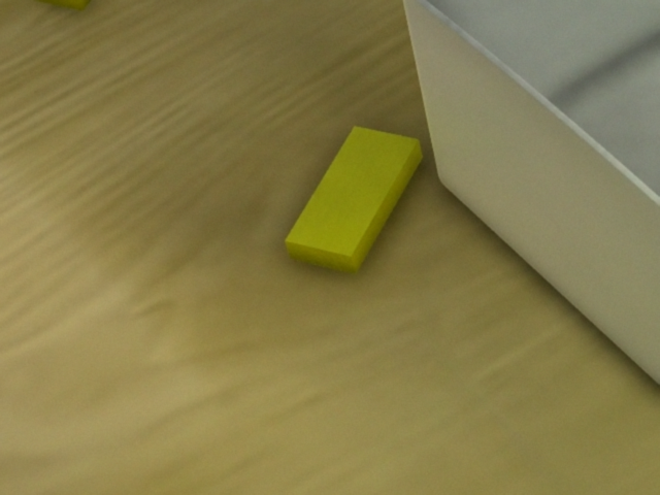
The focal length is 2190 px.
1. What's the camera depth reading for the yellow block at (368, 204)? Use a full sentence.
From the lens, the yellow block at (368, 204) is about 592 mm away.
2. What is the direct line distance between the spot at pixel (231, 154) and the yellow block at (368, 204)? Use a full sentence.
The vector from the spot at pixel (231, 154) to the yellow block at (368, 204) has a length of 53 mm.
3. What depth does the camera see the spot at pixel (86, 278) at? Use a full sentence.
Seen from the camera, the spot at pixel (86, 278) lies at a depth of 603 mm.
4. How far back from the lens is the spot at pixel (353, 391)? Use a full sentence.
The range from the camera to the spot at pixel (353, 391) is 559 mm.
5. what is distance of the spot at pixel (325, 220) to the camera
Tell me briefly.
The spot at pixel (325, 220) sits 591 mm from the camera.
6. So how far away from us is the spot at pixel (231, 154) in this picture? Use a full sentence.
From the lens, the spot at pixel (231, 154) is about 625 mm away.
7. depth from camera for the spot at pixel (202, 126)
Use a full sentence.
Measured from the camera, the spot at pixel (202, 126) is 635 mm away.
